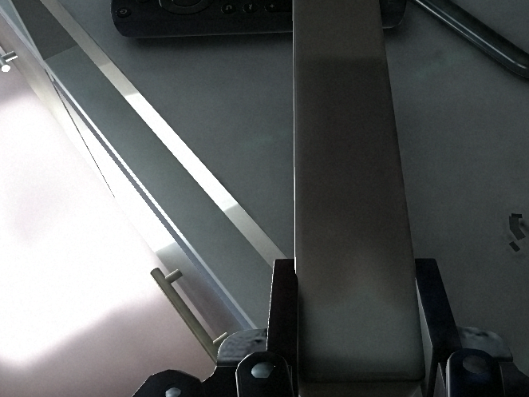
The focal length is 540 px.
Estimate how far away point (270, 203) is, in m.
0.238
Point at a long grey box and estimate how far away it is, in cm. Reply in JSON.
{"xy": [361, 234], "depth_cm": 15.6}
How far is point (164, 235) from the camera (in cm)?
53.3
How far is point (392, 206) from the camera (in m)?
0.161
